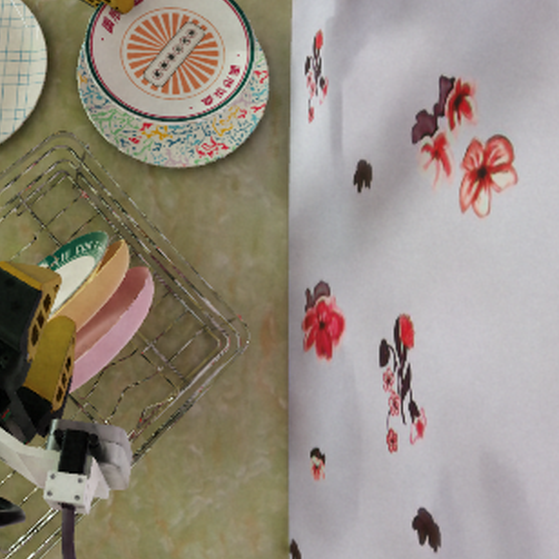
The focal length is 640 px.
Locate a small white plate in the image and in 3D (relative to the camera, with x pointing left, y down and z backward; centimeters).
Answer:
[142,60], at (14.5, -22.2, -62.6)

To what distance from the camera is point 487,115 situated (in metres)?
0.415

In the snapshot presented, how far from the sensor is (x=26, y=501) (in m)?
0.681

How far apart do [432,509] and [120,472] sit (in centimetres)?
25.3

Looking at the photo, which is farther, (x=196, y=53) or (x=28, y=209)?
(x=28, y=209)

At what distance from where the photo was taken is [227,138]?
79.2 centimetres

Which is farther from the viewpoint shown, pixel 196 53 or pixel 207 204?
pixel 207 204

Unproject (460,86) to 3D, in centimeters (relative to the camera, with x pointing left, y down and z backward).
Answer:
(-13.5, -14.2, -44.7)

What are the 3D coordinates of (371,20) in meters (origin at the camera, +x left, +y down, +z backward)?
(-0.091, -0.258, -0.600)

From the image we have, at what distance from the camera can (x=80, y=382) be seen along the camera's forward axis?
54.0 cm

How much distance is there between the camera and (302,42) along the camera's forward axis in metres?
0.800

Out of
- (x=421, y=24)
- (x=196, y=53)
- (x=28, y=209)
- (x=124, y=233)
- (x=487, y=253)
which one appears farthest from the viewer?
(x=124, y=233)

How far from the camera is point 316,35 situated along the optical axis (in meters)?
0.749

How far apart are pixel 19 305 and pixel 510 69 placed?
0.336 metres

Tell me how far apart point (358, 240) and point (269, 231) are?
0.209m

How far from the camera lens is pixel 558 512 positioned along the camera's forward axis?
0.334m

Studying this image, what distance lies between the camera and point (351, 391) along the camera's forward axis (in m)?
0.616

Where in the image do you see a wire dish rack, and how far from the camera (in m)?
[175, 418], 0.640 m

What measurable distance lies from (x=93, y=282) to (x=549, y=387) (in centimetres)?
37.4
